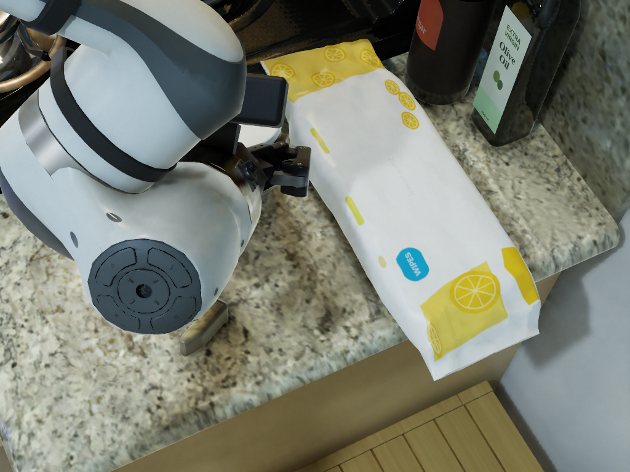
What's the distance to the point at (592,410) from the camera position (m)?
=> 1.279m
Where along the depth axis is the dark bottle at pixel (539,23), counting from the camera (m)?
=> 0.943m
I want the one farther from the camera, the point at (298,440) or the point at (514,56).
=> the point at (298,440)
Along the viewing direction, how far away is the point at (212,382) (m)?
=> 0.935m
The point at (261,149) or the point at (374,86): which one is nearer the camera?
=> the point at (261,149)
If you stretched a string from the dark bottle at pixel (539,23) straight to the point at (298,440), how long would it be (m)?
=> 0.573m
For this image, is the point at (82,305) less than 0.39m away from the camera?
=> no
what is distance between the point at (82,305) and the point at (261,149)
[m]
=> 0.220m
